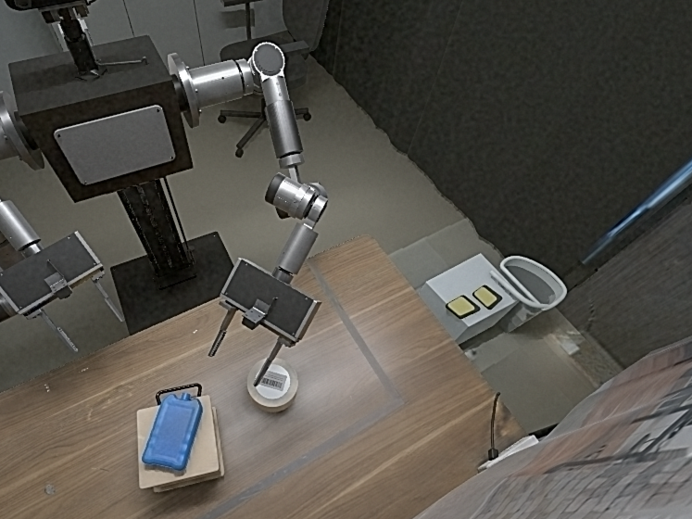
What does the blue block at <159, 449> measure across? 0.3 ft
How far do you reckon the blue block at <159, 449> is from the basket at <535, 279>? 6.1 ft
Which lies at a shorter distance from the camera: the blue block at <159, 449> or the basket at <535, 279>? the blue block
